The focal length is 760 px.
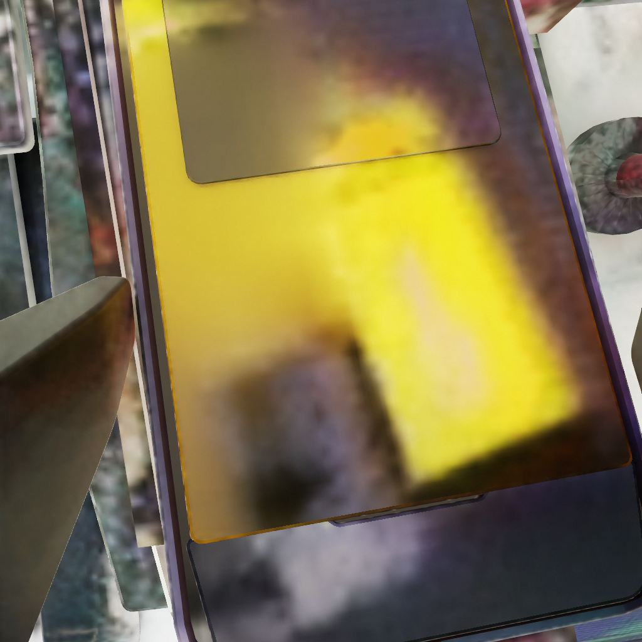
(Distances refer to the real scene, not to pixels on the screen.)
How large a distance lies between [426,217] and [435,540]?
0.05 m

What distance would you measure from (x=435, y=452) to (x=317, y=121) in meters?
0.05

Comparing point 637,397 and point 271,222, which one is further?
point 637,397

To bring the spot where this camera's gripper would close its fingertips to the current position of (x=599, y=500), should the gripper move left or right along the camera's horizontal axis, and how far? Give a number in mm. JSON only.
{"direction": "right", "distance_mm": 31}

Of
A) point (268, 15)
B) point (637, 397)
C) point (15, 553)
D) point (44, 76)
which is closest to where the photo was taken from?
point (15, 553)

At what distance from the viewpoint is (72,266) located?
6.68 inches

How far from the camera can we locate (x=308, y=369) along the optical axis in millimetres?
108

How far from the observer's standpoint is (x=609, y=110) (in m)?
0.23

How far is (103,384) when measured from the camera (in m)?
0.10

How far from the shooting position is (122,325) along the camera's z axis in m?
0.11

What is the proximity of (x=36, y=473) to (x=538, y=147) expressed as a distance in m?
0.09

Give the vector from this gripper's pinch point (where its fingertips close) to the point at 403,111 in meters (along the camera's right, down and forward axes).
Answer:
(0.005, -0.033, 0.006)

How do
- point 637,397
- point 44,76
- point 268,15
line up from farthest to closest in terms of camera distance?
point 637,397 → point 44,76 → point 268,15

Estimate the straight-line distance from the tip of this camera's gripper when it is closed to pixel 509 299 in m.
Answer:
0.02

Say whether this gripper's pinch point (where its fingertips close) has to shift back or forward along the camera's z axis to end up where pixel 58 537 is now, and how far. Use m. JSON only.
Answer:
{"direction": "back", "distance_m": 0.023}

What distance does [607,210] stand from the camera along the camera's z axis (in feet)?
0.71

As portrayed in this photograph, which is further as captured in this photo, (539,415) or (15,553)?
(539,415)

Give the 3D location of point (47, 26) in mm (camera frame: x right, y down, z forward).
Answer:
(-62, -67, 172)

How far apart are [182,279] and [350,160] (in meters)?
0.03

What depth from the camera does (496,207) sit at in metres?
0.12

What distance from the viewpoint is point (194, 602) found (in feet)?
0.34

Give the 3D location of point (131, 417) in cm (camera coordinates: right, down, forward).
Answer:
(-3.4, 1.7, 13.6)

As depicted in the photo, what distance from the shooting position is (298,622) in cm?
9.9

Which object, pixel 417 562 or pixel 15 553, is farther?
pixel 417 562

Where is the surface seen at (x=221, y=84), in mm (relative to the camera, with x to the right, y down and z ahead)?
(-15, -37, 118)

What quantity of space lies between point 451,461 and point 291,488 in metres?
0.02

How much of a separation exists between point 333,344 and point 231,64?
0.05m
